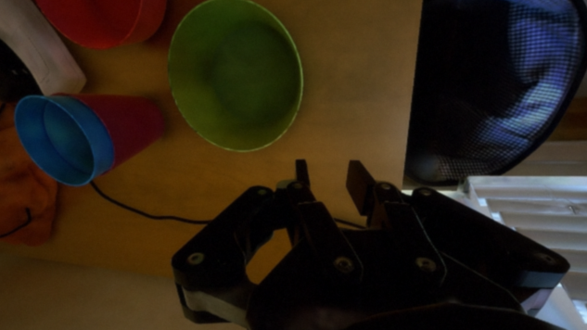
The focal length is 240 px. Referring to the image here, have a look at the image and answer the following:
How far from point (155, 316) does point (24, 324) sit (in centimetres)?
21.2

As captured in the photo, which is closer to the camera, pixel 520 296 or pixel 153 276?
pixel 520 296

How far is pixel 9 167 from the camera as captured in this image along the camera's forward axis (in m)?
0.305

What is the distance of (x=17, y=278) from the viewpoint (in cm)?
46.5

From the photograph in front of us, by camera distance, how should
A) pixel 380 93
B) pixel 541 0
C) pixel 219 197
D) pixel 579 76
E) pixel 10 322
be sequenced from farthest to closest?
pixel 579 76, pixel 541 0, pixel 10 322, pixel 219 197, pixel 380 93

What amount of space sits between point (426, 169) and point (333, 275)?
1.877 feet

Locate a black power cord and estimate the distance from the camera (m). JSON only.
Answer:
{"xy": [27, 209], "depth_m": 0.344}

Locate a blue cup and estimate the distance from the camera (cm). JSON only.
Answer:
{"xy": [82, 145], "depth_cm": 24.5}

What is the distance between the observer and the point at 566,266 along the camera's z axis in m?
0.082

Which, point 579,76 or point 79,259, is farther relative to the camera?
point 579,76

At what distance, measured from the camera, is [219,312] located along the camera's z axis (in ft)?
0.253

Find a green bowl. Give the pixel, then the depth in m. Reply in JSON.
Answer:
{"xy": [244, 77], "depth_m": 0.244}

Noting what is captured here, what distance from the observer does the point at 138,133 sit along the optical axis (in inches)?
9.36

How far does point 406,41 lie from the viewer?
208 millimetres

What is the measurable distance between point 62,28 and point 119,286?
0.413 metres

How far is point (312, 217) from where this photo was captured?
0.310 feet

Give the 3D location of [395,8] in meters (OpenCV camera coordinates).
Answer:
(0.081, -0.124, 0.202)

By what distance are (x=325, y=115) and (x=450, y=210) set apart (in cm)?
15.6

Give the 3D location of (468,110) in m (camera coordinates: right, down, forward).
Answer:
(0.350, -0.107, 0.501)

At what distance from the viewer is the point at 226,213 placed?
3.97 inches
